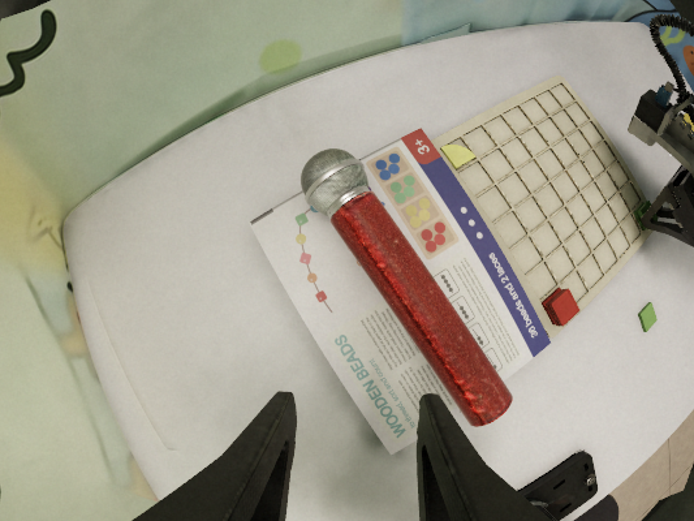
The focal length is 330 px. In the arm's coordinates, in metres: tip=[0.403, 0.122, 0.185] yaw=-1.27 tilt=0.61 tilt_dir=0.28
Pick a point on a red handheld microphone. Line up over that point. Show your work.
Red handheld microphone: pixel (429, 310)
Spot straight below the gripper: (357, 345)
Offset right in the image: about 0.045 m
Offset up in the image: about 0.028 m
Image right, in the arm's axes = (cos(yaw), sin(yaw)) = (cos(-1.27), sin(-1.27)) = (0.296, -0.955)
Image up, in the arm's axes = (-sin(yaw), cos(yaw)) = (0.955, 0.296)
Move = offset right * image right + offset up * image up = 0.045 * (0.296, -0.955) + 0.028 * (0.955, 0.296) = (0.040, -0.035) m
Target = tip + move = (0.403, 0.122) + (0.040, -0.035) = (0.443, 0.087) m
Distance to move = sqrt(0.040^2 + (-0.035)^2) = 0.053 m
Lined up before moving (within 0.02 m)? 0.053 >= 0.02, so no
